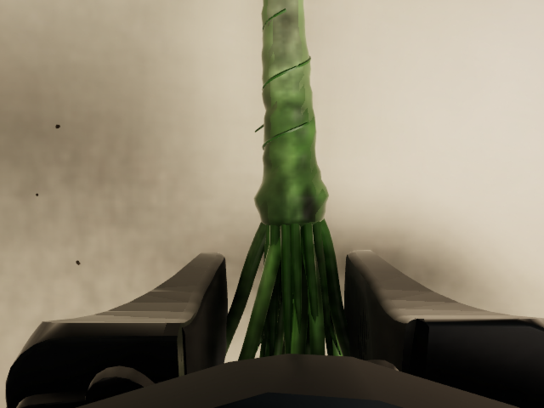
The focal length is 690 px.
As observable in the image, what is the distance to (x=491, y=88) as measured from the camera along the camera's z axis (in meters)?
0.205

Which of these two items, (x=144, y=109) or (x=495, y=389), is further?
(x=144, y=109)

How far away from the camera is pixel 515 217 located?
222mm

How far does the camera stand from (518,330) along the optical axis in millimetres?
94

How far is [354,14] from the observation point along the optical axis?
0.198 metres

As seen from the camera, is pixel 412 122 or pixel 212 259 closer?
pixel 212 259

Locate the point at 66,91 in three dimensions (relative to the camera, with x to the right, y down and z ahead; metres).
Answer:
(-0.063, -0.035, 0.210)

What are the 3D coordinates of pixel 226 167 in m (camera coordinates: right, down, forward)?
(-0.015, -0.012, 0.219)

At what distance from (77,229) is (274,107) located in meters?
0.109

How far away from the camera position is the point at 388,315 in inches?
4.42

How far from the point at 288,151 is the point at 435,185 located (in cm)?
8.7

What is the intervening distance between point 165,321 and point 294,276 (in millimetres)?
49

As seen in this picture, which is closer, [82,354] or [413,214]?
[82,354]

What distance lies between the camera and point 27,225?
0.230 m

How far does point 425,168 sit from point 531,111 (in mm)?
36

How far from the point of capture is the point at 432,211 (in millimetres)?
222

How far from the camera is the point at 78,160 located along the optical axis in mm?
219

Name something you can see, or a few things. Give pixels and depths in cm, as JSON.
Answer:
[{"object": "artificial anthurium plant", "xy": [297, 270], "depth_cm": 14.5}]
